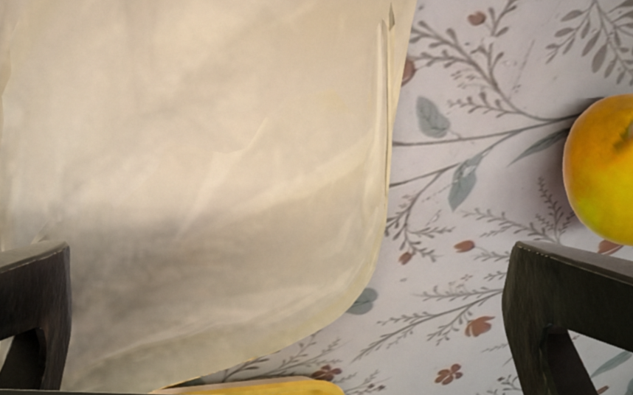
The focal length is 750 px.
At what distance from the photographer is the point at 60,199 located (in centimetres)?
19.9

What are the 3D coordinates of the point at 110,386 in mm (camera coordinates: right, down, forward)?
(-73, 67, 260)

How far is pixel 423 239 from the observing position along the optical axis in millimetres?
328

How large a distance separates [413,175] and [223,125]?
100 millimetres

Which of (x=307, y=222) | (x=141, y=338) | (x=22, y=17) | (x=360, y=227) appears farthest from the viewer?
(x=360, y=227)

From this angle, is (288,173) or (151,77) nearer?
(151,77)

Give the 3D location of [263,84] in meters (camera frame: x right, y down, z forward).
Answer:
(-0.016, -0.034, 0.225)

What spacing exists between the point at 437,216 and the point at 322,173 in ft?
0.244

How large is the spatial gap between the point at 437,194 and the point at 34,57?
0.182 m

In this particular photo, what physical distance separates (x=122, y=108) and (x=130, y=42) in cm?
1.8

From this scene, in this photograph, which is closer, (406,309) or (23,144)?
(23,144)

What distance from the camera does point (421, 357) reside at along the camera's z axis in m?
0.390

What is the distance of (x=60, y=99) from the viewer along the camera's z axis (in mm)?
184

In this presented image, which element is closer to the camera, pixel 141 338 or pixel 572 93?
pixel 141 338

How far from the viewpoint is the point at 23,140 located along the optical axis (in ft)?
0.605

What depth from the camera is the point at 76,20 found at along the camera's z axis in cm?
17.6

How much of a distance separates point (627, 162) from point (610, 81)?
4.7 cm

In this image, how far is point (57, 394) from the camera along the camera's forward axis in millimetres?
47

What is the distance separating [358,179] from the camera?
287 mm

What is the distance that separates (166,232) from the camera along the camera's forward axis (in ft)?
0.745

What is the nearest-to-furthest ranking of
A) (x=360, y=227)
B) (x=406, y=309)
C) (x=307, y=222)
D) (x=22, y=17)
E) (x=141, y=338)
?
(x=22, y=17), (x=141, y=338), (x=307, y=222), (x=360, y=227), (x=406, y=309)

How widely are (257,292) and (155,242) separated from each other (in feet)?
0.202

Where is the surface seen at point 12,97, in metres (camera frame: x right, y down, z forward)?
(-0.073, -0.024, 0.178)
